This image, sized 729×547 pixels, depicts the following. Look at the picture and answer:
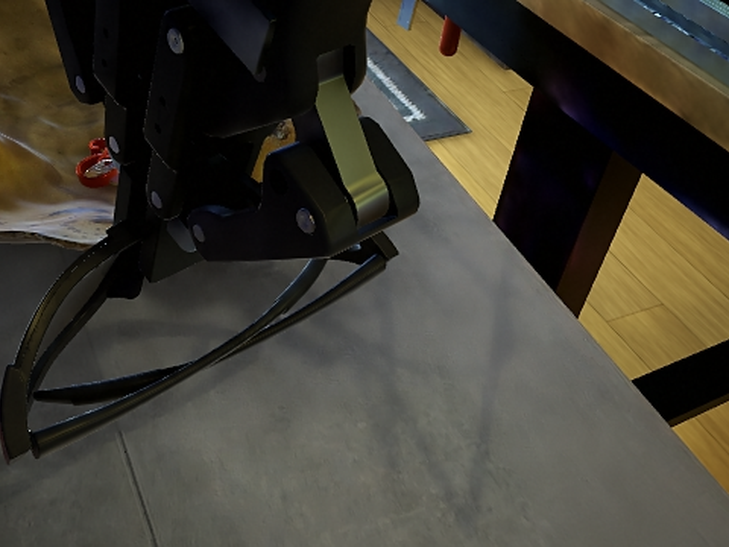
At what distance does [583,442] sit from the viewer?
359 millimetres

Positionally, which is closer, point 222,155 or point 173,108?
point 173,108

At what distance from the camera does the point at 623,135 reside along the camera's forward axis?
0.642 m

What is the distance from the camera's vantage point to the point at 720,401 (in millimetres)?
1289

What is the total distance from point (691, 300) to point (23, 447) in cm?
157.4

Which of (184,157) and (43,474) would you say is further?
(43,474)

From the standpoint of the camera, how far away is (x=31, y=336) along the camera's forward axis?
0.216 meters

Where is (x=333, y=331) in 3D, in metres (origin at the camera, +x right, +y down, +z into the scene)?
(-0.014, 0.027, 0.384)

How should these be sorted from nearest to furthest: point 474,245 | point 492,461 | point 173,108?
point 173,108, point 492,461, point 474,245

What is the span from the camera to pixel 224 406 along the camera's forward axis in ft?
1.130

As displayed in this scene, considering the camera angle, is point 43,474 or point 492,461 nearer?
point 43,474

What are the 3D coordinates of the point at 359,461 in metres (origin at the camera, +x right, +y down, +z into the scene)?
(-0.002, 0.075, 0.335)

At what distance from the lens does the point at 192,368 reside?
238mm

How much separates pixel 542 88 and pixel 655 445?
408mm

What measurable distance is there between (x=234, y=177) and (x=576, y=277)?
0.598m

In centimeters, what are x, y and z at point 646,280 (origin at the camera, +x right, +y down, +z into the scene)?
(53.8, 1.3, 164.3)

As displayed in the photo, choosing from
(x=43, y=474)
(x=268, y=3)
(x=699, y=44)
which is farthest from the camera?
(x=699, y=44)

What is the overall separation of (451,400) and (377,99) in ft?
0.792

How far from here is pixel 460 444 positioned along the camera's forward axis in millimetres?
349

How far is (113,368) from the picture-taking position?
0.350 m

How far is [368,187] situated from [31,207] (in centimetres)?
25.9

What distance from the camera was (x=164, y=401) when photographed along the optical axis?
1.121 feet
